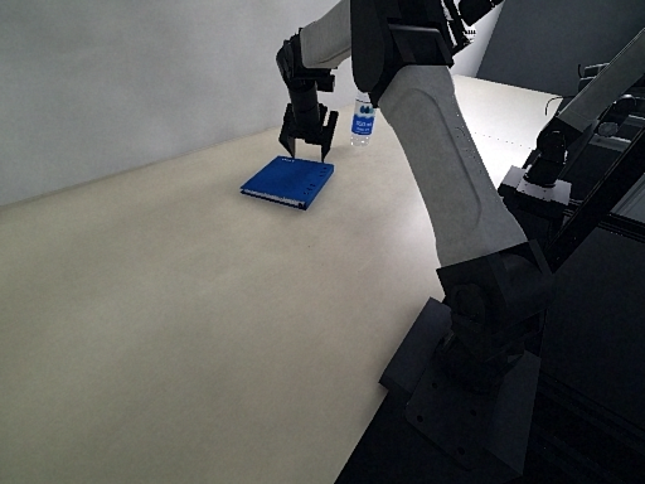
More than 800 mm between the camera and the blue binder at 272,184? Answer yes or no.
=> no
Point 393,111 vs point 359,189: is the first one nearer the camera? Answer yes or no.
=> yes
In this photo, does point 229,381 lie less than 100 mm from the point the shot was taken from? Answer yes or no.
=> no
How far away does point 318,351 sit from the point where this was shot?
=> 346 mm
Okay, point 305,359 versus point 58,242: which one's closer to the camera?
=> point 305,359
